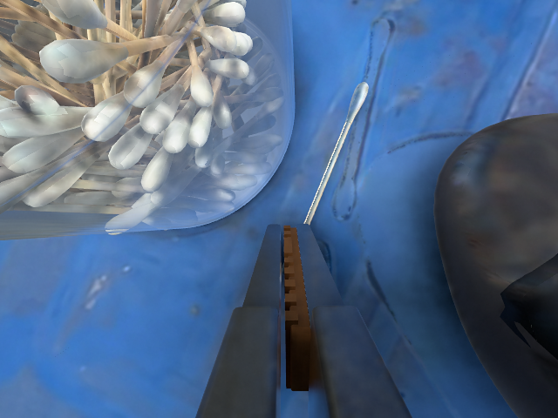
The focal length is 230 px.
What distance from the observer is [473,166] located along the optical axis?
5.0cm

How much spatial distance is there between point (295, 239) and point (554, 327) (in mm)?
51

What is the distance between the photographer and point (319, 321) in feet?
0.098

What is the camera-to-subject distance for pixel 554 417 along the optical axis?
46 mm

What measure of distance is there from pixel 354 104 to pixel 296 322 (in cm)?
7.0

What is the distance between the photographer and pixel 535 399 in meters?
0.047

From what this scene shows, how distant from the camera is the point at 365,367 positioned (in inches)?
0.94

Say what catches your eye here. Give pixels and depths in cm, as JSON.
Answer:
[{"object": "cotton swab", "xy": [355, 107], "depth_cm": 7.6}]

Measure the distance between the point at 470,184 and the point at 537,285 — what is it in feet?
0.071

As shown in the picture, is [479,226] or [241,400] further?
[479,226]

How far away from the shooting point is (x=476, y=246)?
0.158 ft

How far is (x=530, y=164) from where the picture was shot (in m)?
0.046

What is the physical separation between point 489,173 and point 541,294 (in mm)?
24

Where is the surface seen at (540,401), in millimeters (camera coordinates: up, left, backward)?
(-39, -53, -46)

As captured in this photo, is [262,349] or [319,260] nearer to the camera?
[262,349]

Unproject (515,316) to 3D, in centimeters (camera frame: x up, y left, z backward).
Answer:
(-2.1, -4.6, -4.4)

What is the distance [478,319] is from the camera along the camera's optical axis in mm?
52
